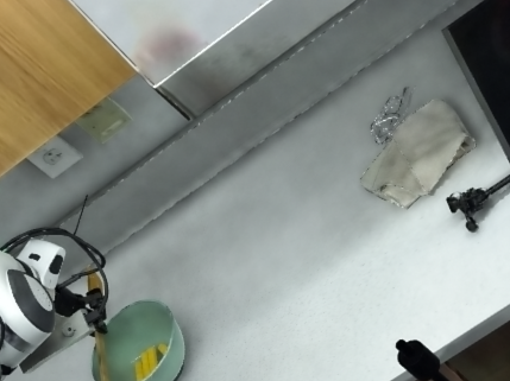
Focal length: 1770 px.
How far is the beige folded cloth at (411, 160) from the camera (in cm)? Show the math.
True size ≈ 17.5 cm
Endpoints: (376, 196), (457, 115)
Size in the image = √((457 − 376)² + (196 − 115)²) = 115 px
Depth = focal length × true size ÷ size in the image = 1770 × 17.5 ÷ 115 = 269.3 cm
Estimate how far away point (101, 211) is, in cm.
304.5
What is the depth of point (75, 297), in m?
2.704
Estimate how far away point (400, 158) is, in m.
2.740
